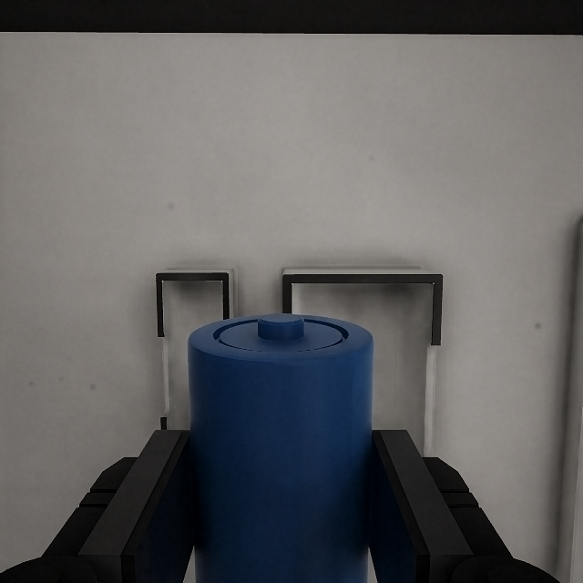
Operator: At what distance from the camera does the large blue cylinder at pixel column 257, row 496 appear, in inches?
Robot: ~3.1 in
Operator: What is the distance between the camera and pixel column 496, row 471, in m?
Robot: ~0.152 m
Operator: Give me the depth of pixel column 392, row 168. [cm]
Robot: ~14.1 cm
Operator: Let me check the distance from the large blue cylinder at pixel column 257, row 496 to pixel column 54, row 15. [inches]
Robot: ~5.4 in
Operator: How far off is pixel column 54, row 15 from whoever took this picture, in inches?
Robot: ~5.5 in
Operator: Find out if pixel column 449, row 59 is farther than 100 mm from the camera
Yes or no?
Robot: yes
